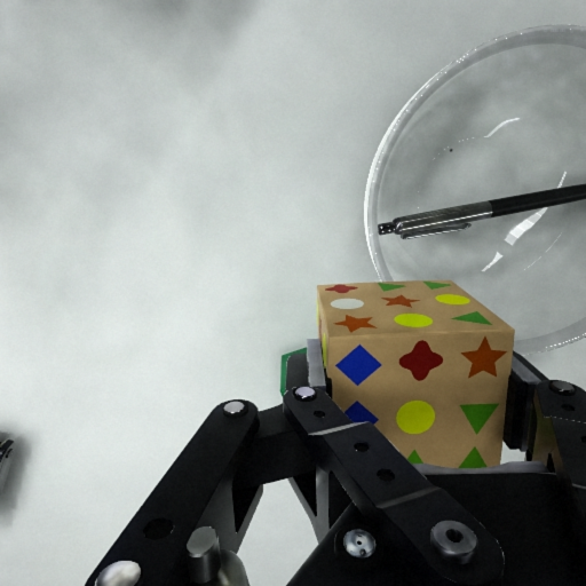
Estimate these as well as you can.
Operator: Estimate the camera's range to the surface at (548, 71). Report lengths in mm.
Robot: ~221 mm
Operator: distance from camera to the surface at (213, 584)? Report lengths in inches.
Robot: ~2.9 in
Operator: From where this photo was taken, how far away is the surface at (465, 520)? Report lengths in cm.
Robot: ~6.8 cm
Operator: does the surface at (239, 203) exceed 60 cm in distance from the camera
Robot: no
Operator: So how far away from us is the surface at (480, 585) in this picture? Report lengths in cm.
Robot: ~5.8 cm
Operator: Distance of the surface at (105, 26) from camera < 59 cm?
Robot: yes
